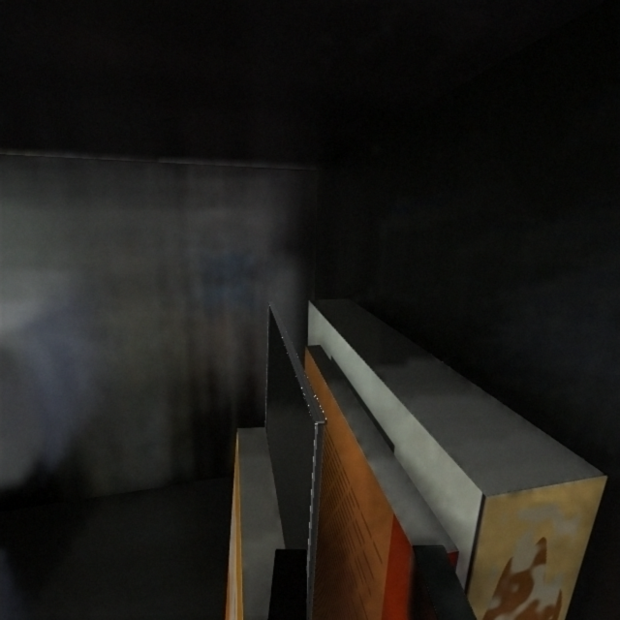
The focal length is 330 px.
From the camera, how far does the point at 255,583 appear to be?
99 mm

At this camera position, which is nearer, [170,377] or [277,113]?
[277,113]

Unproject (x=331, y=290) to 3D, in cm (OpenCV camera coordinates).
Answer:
(1.9, -1.8, 29.3)

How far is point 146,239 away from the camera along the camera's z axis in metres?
0.306

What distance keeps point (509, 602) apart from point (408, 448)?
4.0 cm

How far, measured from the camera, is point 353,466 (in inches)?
4.85

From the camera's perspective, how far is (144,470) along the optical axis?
0.364m

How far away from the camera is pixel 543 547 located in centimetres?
7.8

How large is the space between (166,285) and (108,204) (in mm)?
83

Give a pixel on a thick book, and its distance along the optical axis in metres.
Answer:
(472,477), 0.076 metres

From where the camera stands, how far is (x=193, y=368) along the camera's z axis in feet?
1.138

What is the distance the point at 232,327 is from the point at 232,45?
0.273 metres

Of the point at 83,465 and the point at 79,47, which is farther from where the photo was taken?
the point at 83,465

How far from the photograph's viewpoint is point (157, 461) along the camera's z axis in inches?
14.35

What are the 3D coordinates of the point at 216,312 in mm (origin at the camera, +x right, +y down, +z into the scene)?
(-95, 2, 337)

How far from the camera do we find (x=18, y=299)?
295 mm

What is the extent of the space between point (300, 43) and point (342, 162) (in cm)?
16.3
